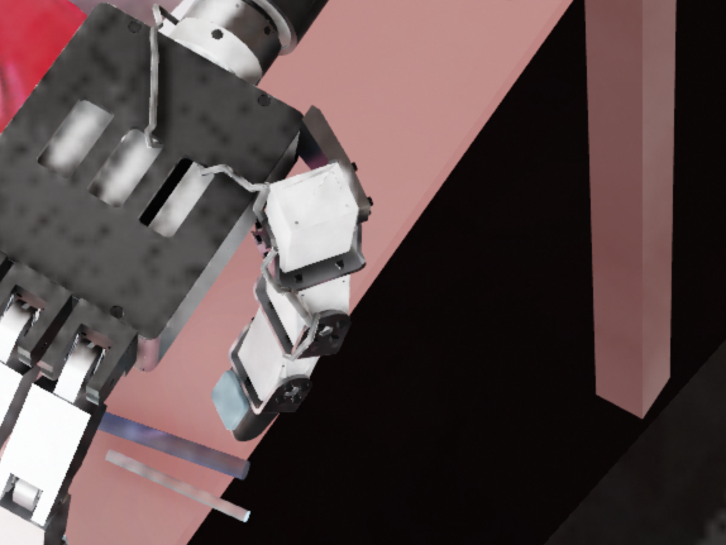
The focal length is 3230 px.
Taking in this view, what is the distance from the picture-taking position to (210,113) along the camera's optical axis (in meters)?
1.318

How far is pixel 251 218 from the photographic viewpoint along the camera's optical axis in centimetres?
132.2

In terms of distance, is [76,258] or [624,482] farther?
[624,482]

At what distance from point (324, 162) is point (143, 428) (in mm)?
323

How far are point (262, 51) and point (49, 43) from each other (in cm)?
25.0

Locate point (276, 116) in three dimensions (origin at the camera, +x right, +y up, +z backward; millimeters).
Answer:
(-35, 64, -1320)

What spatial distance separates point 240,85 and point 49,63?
0.255 m

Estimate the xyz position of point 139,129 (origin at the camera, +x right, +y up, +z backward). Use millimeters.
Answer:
(-91, 58, -1314)

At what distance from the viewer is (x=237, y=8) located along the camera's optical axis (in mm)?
1335

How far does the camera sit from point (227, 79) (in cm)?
132.5

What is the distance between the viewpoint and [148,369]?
1.300 m

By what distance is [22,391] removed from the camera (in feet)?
4.209

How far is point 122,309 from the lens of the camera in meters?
1.277

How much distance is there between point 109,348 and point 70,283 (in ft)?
0.099

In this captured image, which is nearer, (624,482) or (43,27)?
(43,27)

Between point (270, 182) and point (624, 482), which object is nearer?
point (270, 182)

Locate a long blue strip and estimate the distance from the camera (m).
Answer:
(153,440), 1.589 m

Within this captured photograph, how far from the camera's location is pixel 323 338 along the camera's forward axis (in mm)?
1352
